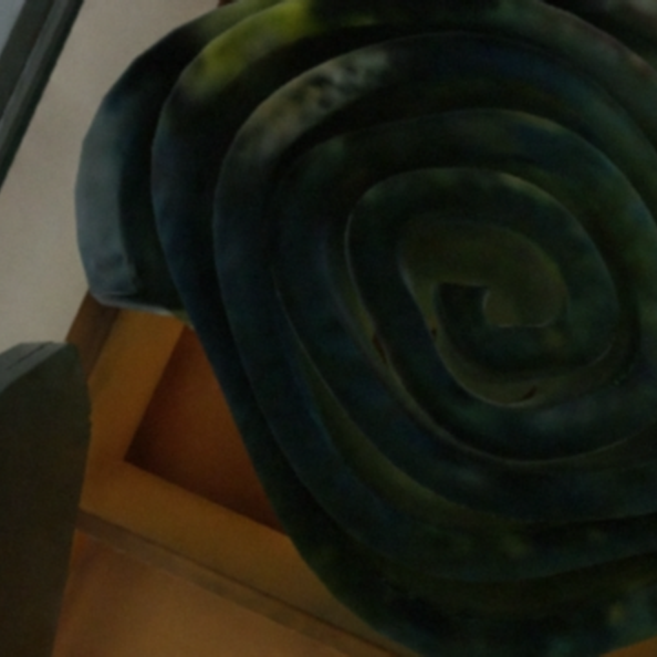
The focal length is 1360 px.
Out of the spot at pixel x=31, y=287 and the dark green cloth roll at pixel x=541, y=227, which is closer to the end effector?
the dark green cloth roll
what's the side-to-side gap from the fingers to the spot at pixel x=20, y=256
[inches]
2.8 in left
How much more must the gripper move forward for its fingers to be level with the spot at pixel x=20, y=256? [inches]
2.2 in
